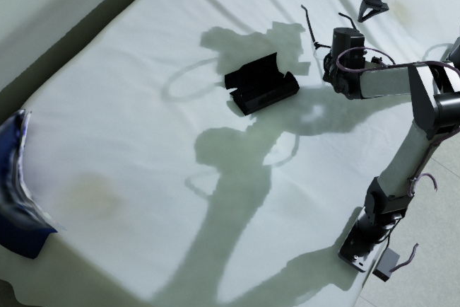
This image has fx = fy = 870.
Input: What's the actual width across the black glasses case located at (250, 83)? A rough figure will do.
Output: 0.1 m, roughly.
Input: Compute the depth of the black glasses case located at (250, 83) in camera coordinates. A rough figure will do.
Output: The black glasses case located at (250, 83) sits about 2.0 m away.
